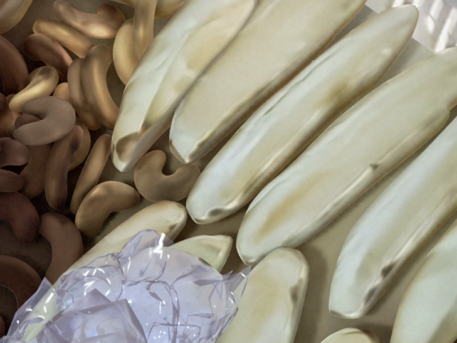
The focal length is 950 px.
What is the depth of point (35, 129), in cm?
100.4
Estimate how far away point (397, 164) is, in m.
1.030
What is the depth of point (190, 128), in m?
1.018
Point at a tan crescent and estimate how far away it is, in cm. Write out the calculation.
Pixel: (99, 58)
Endpoints: (94, 45), (103, 125)
Size in the image = √((103 − 94)² + (125 − 45)²) = 81 px
Actual size ≈ 9.6 cm
Depth = focal length × actual size / size in the image = 950 × 9.6 / 81 = 112.6 cm
